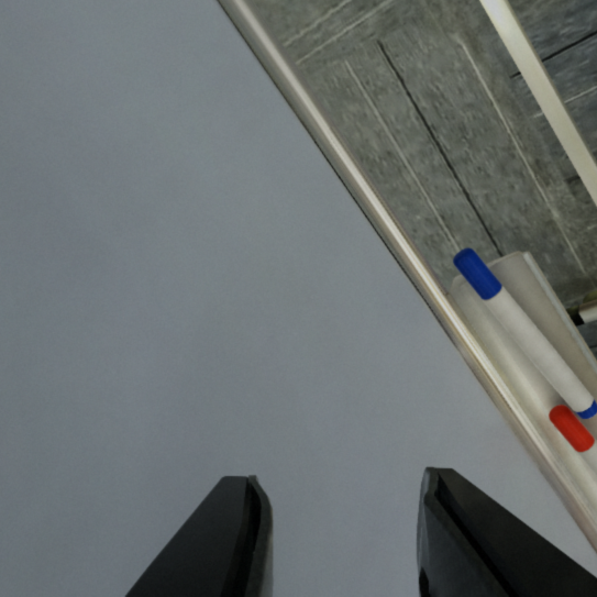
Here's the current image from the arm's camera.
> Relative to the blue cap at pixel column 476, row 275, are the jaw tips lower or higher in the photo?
Lower
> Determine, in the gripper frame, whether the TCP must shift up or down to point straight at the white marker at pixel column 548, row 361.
down
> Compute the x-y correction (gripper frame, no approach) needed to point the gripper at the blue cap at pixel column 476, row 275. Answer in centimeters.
right: 7.3; down: 4.3
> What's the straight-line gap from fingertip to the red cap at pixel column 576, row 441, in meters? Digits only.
0.265
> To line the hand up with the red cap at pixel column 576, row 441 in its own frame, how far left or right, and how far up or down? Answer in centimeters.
right: 12.7; down: 12.6
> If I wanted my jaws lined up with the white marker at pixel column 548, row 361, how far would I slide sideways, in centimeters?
right: 10.7
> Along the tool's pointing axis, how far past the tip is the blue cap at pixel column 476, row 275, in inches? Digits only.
7.9
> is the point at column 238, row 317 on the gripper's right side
No
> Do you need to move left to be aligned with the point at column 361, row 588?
No
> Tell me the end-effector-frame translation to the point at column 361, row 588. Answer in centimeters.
right: 1.3; down: 9.6; forward: 8.0
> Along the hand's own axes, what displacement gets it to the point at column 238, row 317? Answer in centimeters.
left: 2.3; down: 2.2; forward: 11.2
